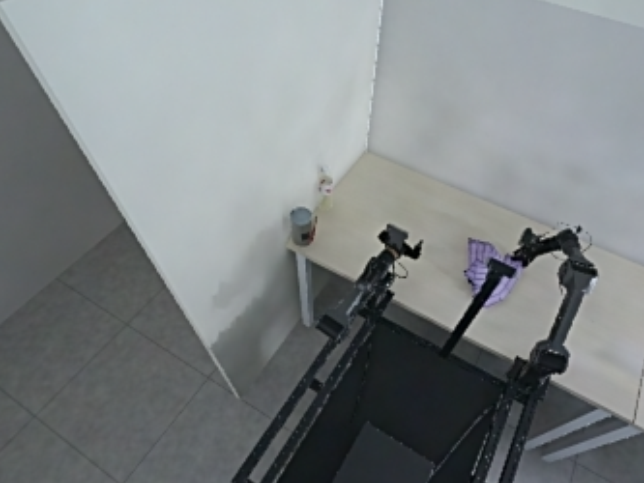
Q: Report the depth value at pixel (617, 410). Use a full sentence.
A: Looking through the camera, pixel (617, 410) is about 1.22 metres away.
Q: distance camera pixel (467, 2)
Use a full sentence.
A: The estimated depth of pixel (467, 2) from the camera is 1.37 metres.
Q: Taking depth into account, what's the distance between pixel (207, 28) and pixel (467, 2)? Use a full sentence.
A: From pixel (207, 28) to pixel (467, 2) it is 0.92 metres.
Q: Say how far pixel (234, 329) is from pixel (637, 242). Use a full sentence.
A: The segment joining pixel (234, 329) and pixel (637, 242) has a length of 1.65 metres.
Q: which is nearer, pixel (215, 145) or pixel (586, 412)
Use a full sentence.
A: When pixel (215, 145) and pixel (586, 412) are compared by distance to the camera, the closer is pixel (215, 145).
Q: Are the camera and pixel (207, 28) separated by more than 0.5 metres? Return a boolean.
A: true
